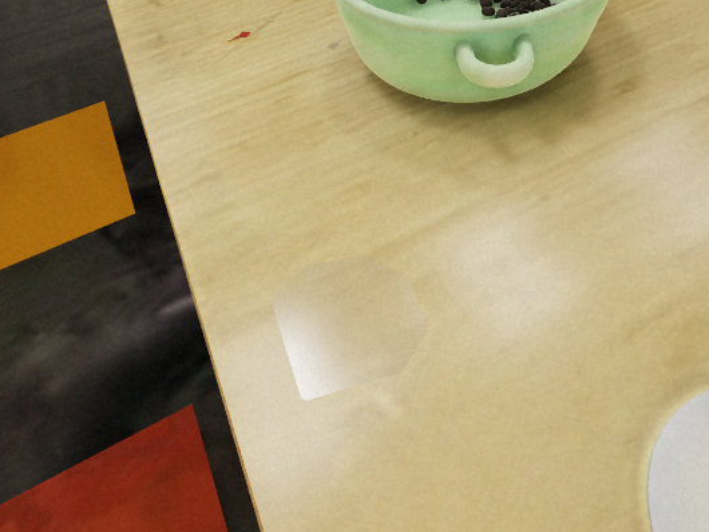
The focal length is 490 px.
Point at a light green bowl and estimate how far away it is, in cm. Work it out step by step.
Location: (496, 50)
Edges: (337, 6), (605, 6)
Size in the image = 605 - 337 = 268 px
True size: about 13.1 cm
Depth = focal length * true size / size in the image = 490 * 13.1 / 268 = 24.0 cm
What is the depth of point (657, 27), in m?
0.300
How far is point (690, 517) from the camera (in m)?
0.145
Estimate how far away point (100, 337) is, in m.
1.144
